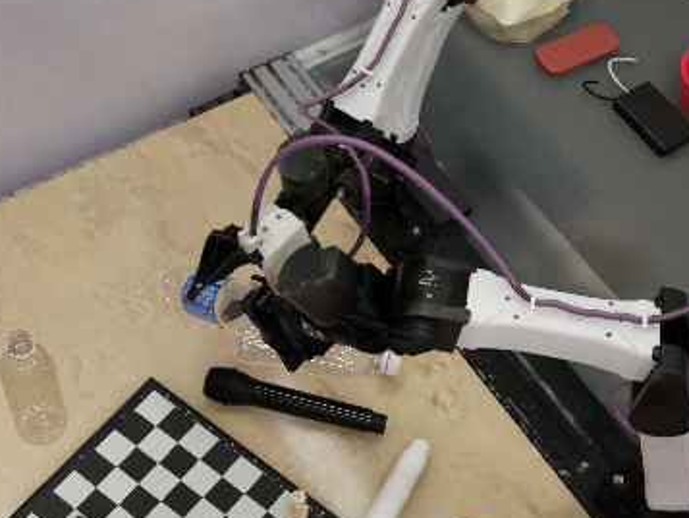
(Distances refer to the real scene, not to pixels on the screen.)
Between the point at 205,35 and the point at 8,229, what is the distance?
0.388 metres

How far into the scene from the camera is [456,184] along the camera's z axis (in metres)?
1.791

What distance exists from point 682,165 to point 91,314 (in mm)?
883

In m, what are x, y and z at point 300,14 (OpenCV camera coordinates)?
(-0.066, -0.361, 1.873)

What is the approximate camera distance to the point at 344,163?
146.9cm

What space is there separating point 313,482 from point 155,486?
0.194m

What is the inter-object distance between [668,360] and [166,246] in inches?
31.68

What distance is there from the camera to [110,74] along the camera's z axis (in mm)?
1724

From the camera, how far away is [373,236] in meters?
1.732

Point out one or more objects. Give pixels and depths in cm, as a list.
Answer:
- black microphone (246, 389): 153.7 cm

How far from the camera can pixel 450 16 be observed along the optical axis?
1.516 metres

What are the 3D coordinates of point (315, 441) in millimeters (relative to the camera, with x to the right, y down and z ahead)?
(-36, 230, 1550)

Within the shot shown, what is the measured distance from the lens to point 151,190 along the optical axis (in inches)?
68.88

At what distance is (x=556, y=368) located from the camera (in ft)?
5.353

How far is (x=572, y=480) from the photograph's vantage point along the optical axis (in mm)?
1545
